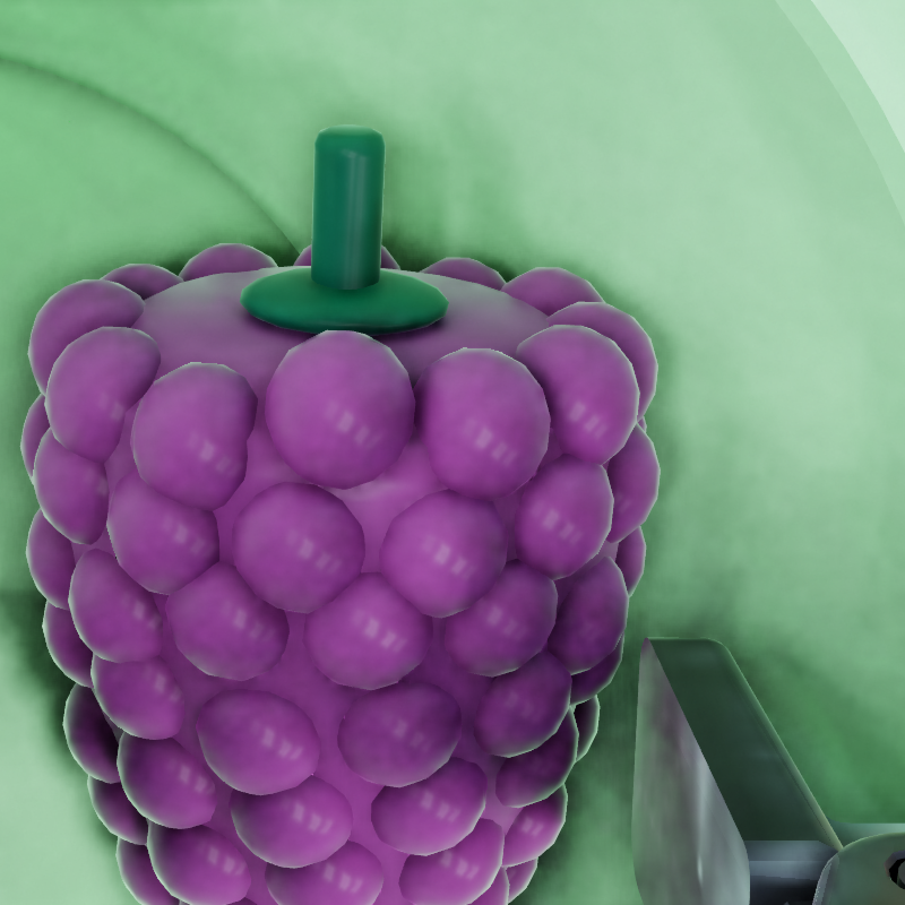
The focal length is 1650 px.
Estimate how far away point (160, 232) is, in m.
0.141
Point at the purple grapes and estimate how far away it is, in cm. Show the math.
Pixel: (439, 568)
Opposite edges: (35, 514), (649, 514)
Size in the image = 649 − 35 = 614 px
Physical size ≈ 4.5 cm
Depth = focal length × physical size / size in the image = 1650 × 4.5 / 614 = 12.1 cm
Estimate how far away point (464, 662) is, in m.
0.118
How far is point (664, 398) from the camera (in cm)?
13.9
